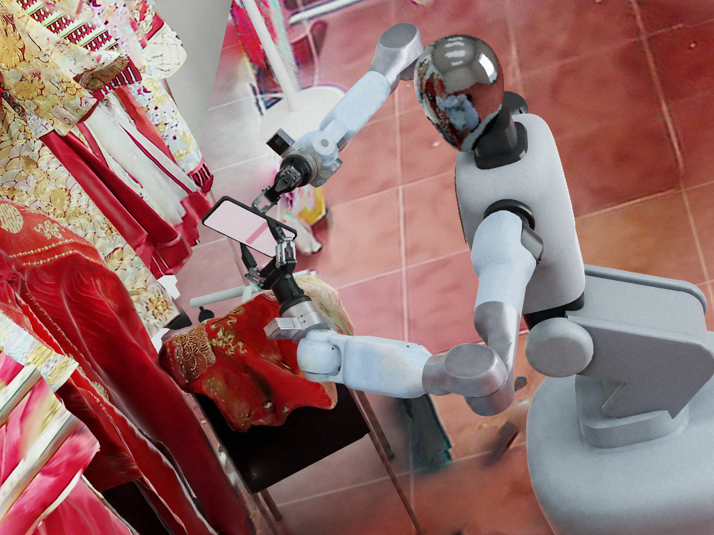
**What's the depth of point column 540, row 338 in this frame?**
3.40 m.

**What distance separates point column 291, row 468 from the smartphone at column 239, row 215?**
0.71 m.

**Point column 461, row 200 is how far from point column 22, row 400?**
1.08 m.

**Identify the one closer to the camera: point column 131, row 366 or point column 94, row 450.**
Point column 94, row 450.

